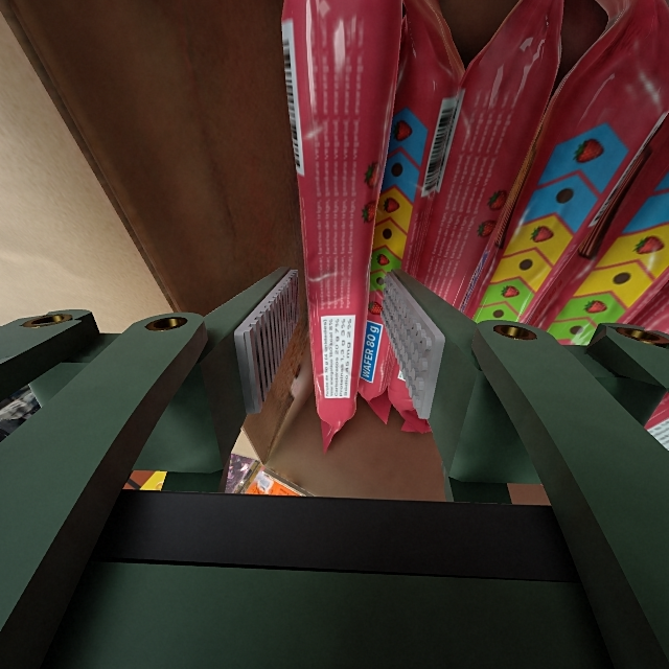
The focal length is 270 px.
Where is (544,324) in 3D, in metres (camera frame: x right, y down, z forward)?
(0.094, -0.004, 0.119)

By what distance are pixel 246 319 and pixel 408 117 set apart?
0.092 meters

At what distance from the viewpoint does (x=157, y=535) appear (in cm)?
2.0

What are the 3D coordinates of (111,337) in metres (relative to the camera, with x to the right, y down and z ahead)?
(-0.041, 0.000, 0.050)

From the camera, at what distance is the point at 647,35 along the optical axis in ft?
0.204

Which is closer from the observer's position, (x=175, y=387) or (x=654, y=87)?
(x=175, y=387)

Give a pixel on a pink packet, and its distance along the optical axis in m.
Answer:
(348, 83), 0.064 m

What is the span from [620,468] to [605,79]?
10.4cm

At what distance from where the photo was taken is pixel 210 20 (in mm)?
70

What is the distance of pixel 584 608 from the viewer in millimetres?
16

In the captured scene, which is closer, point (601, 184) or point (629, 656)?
point (629, 656)

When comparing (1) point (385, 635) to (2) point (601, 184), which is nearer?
(1) point (385, 635)

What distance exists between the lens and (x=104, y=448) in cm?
2.1

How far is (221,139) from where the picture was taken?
0.083 metres

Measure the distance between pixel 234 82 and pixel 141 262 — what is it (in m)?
0.062

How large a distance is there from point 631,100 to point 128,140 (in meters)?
0.128

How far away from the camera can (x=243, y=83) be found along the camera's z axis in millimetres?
84

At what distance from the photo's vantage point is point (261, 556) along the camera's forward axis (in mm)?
19
